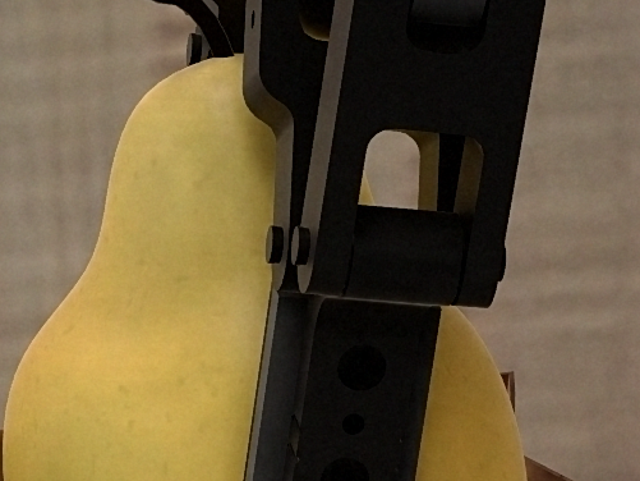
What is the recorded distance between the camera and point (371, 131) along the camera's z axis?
608mm

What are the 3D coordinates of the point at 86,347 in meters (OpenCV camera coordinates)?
(-0.032, 0.015, 0.672)

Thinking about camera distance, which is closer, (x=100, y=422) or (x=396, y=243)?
(x=396, y=243)

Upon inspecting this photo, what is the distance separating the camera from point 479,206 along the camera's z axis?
0.614m

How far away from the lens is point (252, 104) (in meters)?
0.644

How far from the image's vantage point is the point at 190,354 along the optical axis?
662 millimetres

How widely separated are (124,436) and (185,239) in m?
0.029

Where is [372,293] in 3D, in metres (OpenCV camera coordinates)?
(0.007, 0.007, 0.618)

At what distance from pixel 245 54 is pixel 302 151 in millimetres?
19

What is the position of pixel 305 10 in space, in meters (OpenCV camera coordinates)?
(-0.002, -0.031, 0.649)

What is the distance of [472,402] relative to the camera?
0.674 meters

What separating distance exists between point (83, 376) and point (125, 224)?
0.023 meters

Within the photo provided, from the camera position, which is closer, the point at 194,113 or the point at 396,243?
the point at 396,243

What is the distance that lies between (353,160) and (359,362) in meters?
0.044

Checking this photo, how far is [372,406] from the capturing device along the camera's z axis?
2.103 ft

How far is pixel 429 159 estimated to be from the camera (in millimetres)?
644

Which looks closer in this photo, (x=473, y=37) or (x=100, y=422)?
(x=473, y=37)

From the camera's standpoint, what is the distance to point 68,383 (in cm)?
67.2

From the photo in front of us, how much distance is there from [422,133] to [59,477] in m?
0.073

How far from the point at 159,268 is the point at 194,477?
3.1cm

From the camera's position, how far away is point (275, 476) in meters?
0.650
